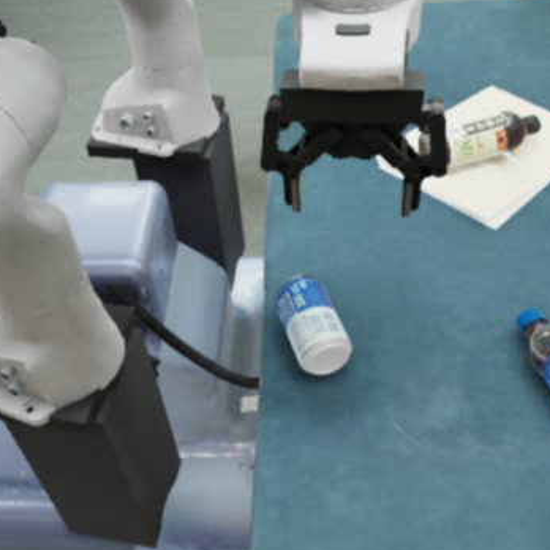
**Question:** Distance of the spot at pixel (x=512, y=446) from camera < 1.6 m?
**Answer:** Yes.

**Question:** Now find how far the spot at pixel (x=430, y=508) is from the spot at pixel (x=528, y=207).
**Answer:** About 0.484 m.

**Question:** Need depth of the spot at pixel (x=528, y=207) from the camera.
**Answer:** About 1.008 m.

**Question:** Give the depth of the spot at pixel (x=443, y=471) relative to the camera.
**Answer:** About 0.749 m.

